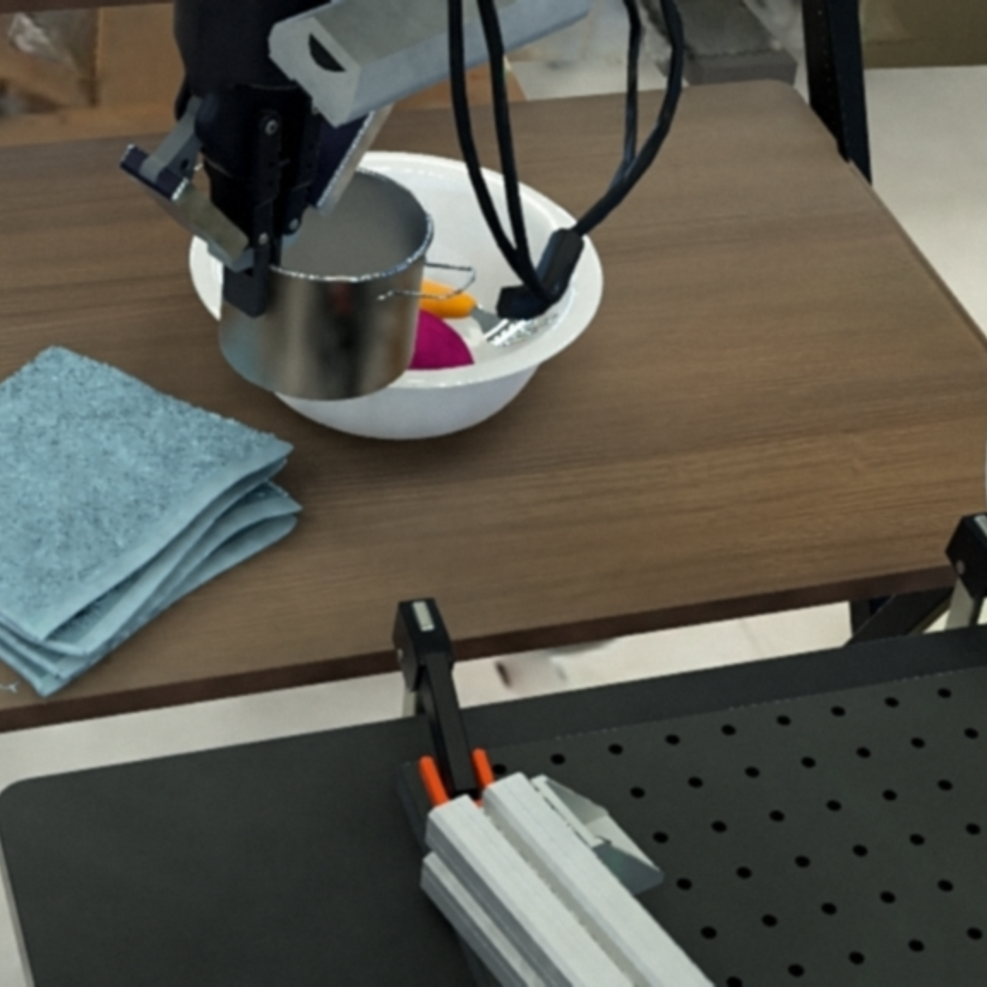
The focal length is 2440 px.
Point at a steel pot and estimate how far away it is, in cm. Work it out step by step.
Pixel: (370, 239)
Edges: (260, 385), (431, 214)
Size in pixels = sqrt((431 - 260)**2 + (385 - 214)**2) = 242 px
Physical size ~ 10.6 cm
Distance from the camera = focal length * physical size / size in pixels = 2440 * 10.6 / 242 = 106.9 cm
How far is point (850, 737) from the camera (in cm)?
102.4
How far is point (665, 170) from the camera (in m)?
1.442
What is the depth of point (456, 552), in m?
1.160
